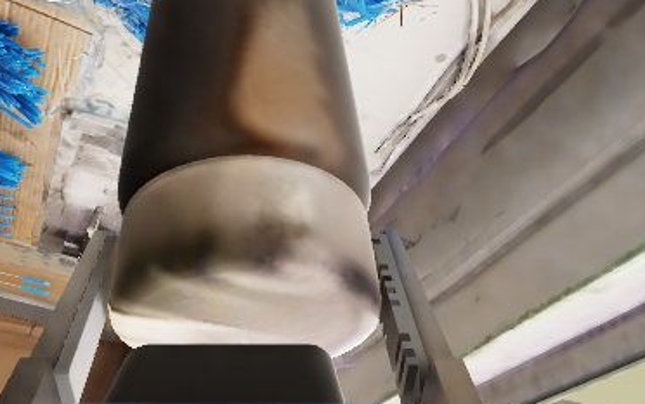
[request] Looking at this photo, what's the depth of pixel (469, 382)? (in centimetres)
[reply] Maybe 10.9 centimetres.
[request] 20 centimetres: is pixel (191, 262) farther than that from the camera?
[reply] No
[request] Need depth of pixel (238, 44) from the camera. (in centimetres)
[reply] About 14.7 centimetres.
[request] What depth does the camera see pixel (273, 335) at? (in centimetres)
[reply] 14.4 centimetres or so.
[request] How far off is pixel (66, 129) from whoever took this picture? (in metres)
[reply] The camera is 0.607 metres from pixel (66, 129).
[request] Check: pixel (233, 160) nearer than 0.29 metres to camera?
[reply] Yes
